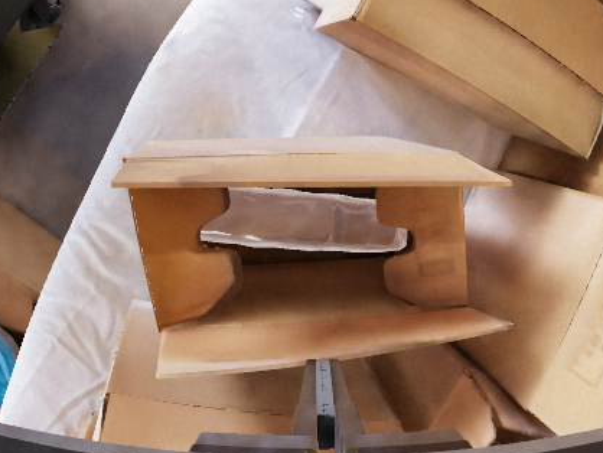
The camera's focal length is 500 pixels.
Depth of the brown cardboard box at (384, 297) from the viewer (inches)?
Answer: Its depth is about 11.8 in.
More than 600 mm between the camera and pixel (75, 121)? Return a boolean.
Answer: true
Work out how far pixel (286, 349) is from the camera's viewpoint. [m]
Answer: Around 0.223 m.
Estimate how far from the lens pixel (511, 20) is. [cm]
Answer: Estimated at 23.8 cm.
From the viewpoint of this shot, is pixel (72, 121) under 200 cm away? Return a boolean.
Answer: true
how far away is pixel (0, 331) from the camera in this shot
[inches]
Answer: About 28.4 in.
